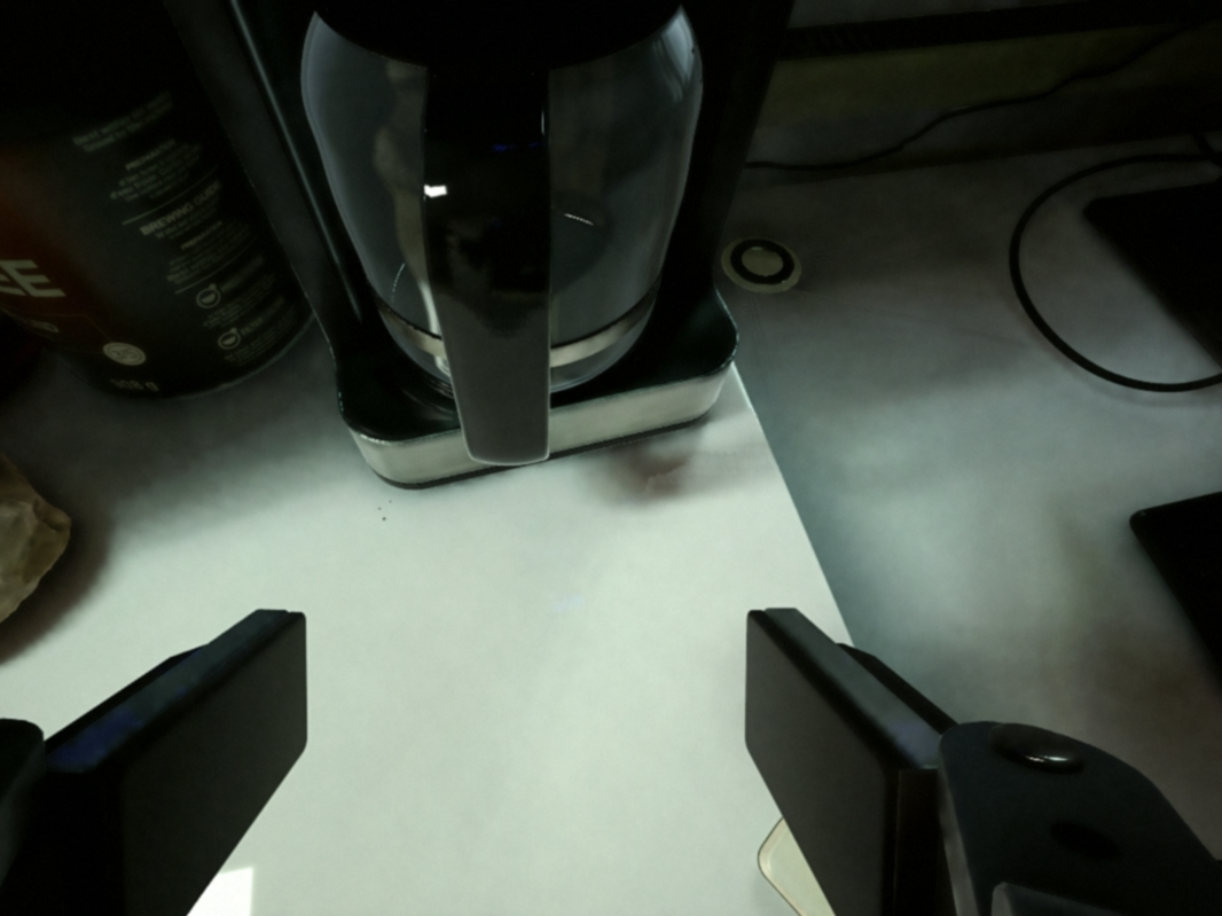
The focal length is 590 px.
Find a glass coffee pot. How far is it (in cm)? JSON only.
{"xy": [532, 202], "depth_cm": 13.5}
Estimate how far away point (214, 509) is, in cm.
30.7
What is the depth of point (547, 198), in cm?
13.6
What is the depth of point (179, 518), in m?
0.304
